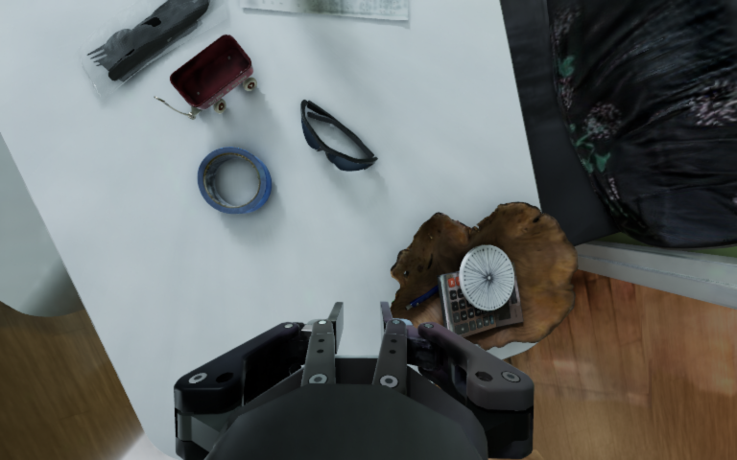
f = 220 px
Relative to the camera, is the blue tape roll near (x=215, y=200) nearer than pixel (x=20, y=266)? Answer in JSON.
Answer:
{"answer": true}
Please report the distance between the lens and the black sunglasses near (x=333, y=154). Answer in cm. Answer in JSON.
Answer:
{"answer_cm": 31.9}
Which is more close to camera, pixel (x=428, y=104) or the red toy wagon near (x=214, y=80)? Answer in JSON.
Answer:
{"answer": "red toy wagon near (x=214, y=80)"}
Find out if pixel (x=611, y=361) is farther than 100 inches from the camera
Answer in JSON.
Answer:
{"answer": false}
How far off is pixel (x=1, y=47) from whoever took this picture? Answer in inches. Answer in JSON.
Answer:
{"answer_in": 11.8}
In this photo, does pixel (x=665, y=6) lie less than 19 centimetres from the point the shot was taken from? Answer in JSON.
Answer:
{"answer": false}
